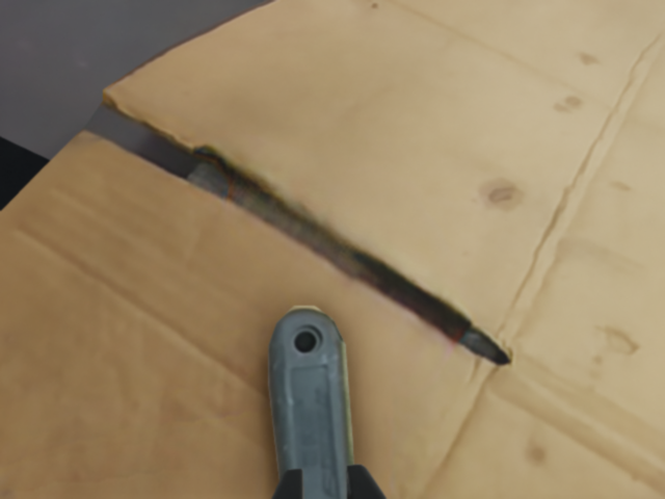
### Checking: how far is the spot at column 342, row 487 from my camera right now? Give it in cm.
17.8 centimetres

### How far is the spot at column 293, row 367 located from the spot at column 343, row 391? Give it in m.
0.018 metres

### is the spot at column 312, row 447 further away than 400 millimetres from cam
no

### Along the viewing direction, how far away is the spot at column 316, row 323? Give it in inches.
7.9 inches

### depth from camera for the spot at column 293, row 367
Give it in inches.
7.7 inches

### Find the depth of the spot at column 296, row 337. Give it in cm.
19.9 centimetres

